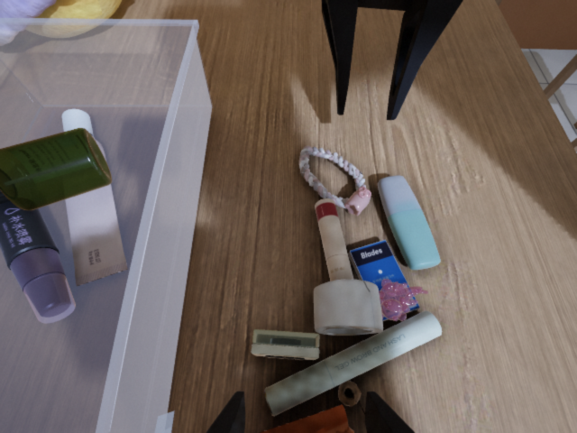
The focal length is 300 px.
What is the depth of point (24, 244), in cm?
18.8
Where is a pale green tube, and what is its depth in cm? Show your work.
Location: (286, 390)
Opposite edges: (267, 403), (438, 320)
Size in pixels = sqrt((438 - 267)^2 + (403 - 320)^2) = 190 px
Real size: about 11.0 cm
Depth = focal length * real size / size in pixels = 300 * 11.0 / 190 = 17.4 cm
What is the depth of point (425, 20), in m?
0.16
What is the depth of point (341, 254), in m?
0.20
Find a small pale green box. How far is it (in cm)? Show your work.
Location: (291, 344)
Opposite edges: (252, 342), (318, 347)
Size in pixels = sqrt((318 - 252)^2 + (347 - 342)^2) = 66 px
Real size: about 3.7 cm
Depth = focal length * real size / size in pixels = 300 * 3.7 / 66 = 16.8 cm
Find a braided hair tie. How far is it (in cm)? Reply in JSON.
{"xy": [358, 206], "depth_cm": 22.0}
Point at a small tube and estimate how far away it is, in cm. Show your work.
Location: (336, 266)
Opposite edges: (322, 242), (343, 237)
Size in pixels = sqrt((343 - 322)^2 + (242 - 237)^2) = 22 px
Real size: about 1.5 cm
Depth = focal length * real size / size in pixels = 300 * 1.5 / 22 = 20.5 cm
